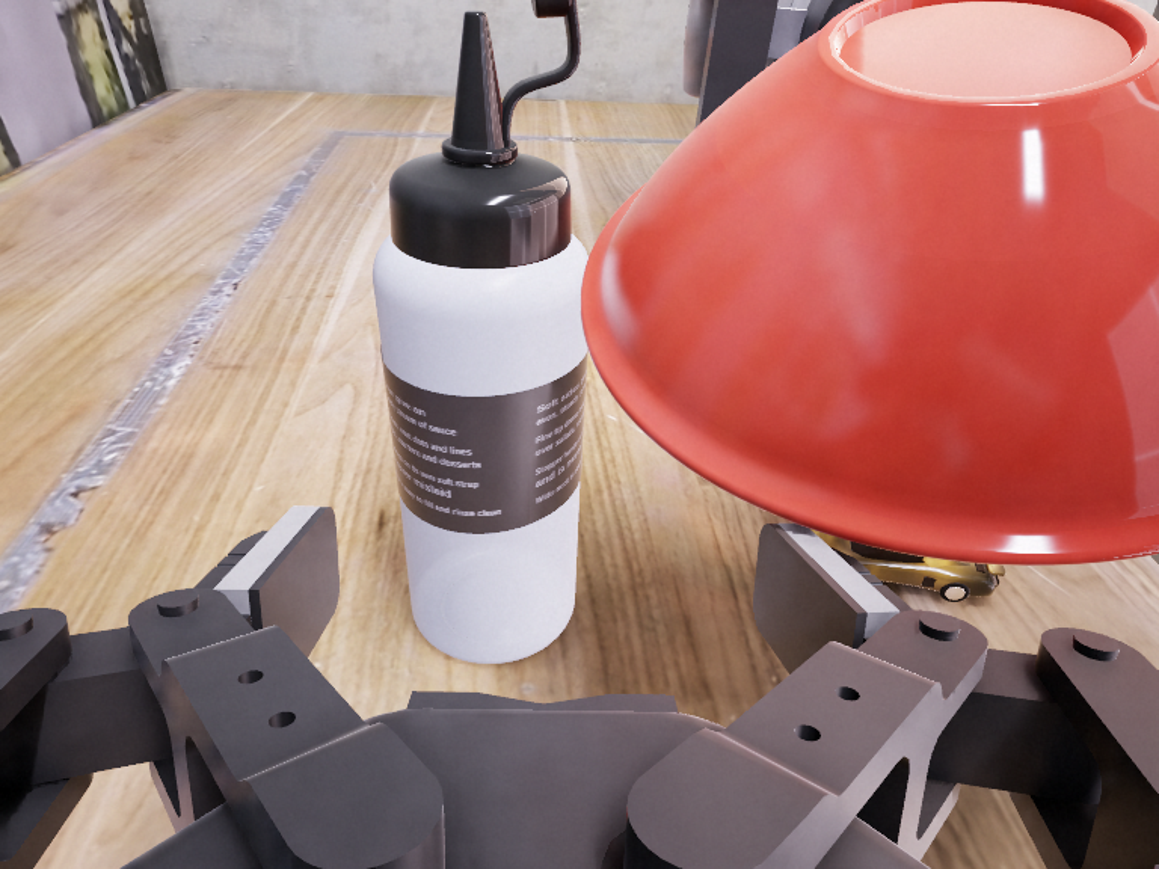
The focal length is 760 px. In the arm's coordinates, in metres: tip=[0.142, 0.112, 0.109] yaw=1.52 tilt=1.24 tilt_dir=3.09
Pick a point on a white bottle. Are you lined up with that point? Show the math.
White bottle: pixel (476, 566)
Where the gripper would land if lowered straight down: (543, 835)
Offset right in the image ≈ -0.023 m
Offset up in the image ≈ 0.057 m
Image right, in the arm's axes = (cos(yaw), sin(yaw)) = (cos(1.52), sin(1.52)) = (0.051, 0.999)
Image up, in the arm's axes = (-sin(yaw), cos(yaw)) = (-0.999, 0.051)
Move = offset right × image right + offset up × image up = -0.023 × (0.051, 0.999) + 0.057 × (-0.999, 0.051) = (-0.058, -0.020) m
New position = tip + move = (0.142, 0.112) + (-0.058, -0.020) = (0.084, 0.092) m
Distance to move = √((-0.058)² + (-0.020)²) = 0.061 m
Lined up (within 0.02 m)? 0.061 ≥ 0.02, so no
